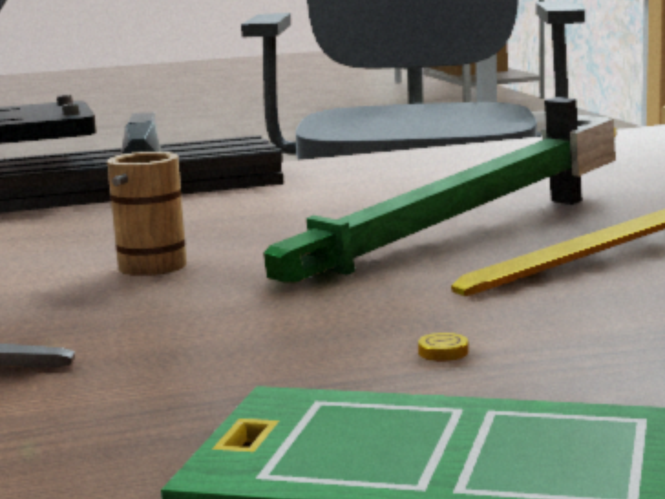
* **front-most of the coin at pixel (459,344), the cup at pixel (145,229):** the coin
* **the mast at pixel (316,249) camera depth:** 52 cm
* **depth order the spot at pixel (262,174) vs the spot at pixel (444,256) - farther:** the spot at pixel (262,174)
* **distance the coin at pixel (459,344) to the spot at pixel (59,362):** 14 cm
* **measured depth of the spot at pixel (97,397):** 40 cm
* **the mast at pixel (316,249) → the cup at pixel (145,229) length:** 8 cm
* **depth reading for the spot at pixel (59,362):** 43 cm
